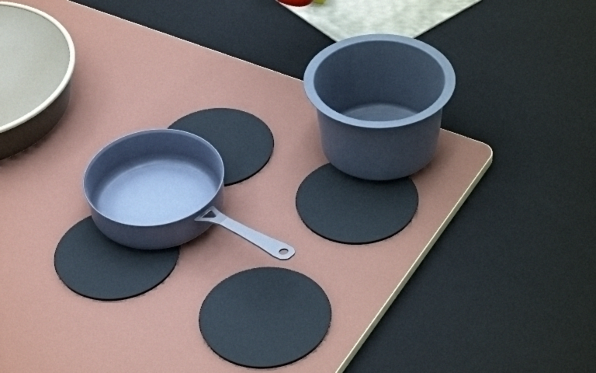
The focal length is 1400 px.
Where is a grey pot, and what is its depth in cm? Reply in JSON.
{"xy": [404, 78], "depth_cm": 125.4}
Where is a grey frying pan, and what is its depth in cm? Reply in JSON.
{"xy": [134, 172], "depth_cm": 123.2}
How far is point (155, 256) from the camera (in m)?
1.159
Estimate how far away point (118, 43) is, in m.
1.374
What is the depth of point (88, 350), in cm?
109.3
